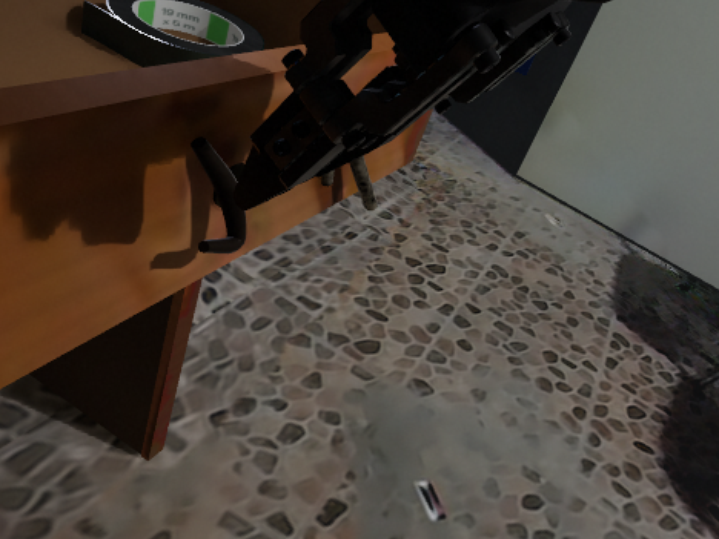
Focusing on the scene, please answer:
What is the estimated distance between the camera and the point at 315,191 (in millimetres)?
363

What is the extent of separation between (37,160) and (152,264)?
83mm

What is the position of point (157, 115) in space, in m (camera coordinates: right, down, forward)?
(-0.065, -0.052, 0.225)

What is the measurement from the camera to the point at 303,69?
6.74 inches

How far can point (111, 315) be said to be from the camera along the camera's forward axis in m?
0.271

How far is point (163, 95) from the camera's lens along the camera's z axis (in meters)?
0.221

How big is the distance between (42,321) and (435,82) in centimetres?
16.4

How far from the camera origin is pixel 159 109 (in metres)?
0.224

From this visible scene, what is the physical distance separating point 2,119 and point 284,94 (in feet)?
0.393

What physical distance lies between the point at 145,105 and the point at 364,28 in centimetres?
8.2

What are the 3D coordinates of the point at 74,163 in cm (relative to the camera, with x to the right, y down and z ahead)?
(-8.3, -3.3, 20.8)

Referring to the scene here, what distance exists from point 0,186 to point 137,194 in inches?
2.04

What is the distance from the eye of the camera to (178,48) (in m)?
0.405

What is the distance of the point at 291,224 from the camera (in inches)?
14.25

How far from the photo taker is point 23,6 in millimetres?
431

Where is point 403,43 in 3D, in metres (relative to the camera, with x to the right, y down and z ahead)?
(0.013, -0.061, 0.166)

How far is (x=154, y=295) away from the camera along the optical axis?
28.9 centimetres
